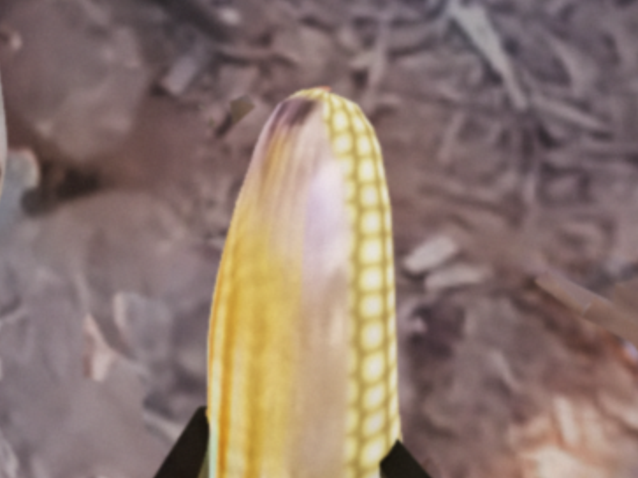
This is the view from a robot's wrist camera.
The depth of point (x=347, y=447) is 10 cm.
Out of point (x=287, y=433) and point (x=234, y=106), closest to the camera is point (x=287, y=433).
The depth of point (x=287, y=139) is 10 cm.
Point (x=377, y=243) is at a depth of 11 cm.
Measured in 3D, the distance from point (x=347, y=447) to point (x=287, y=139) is 7 cm.
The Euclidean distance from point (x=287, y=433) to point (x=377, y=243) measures 5 cm.
